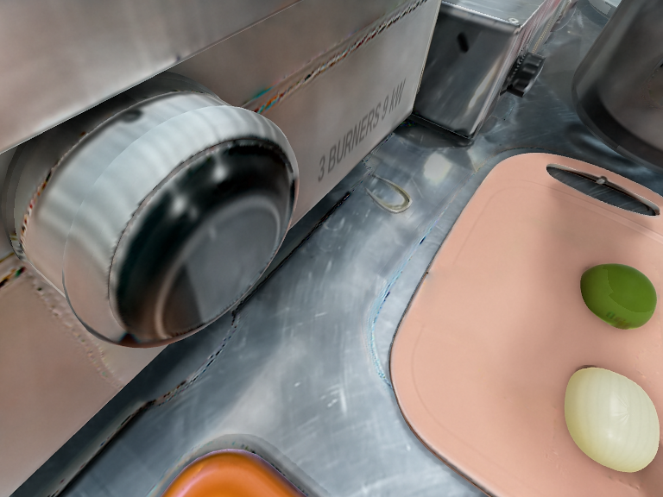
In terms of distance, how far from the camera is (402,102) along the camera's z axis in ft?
0.79

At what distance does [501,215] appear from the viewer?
0.33 meters

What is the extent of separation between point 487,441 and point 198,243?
22.9cm

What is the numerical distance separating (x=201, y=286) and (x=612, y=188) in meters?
0.43

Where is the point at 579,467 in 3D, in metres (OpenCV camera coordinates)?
(0.157, 0.138, 0.217)

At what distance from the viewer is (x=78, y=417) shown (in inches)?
5.29

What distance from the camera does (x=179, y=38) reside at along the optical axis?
7.5 cm

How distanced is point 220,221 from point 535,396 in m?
0.25

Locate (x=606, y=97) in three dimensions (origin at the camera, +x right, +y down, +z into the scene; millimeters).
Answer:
(296, -163, 371)

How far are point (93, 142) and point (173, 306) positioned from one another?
46 mm

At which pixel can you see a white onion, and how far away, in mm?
[620,424], 212 mm

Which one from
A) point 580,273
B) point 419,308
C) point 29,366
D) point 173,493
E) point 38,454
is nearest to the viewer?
point 29,366

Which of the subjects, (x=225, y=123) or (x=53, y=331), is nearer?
(x=225, y=123)

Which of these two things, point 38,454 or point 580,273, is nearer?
point 38,454

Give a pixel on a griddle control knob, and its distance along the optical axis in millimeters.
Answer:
[142,174], 66 millimeters

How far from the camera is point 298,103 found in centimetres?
14.5

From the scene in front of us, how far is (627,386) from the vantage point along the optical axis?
226 mm

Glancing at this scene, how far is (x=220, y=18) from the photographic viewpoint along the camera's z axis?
0.264ft

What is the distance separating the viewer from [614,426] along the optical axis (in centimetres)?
21.2

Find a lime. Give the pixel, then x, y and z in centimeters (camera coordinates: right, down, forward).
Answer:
(630,290), at (22.5, 3.1, 25.9)
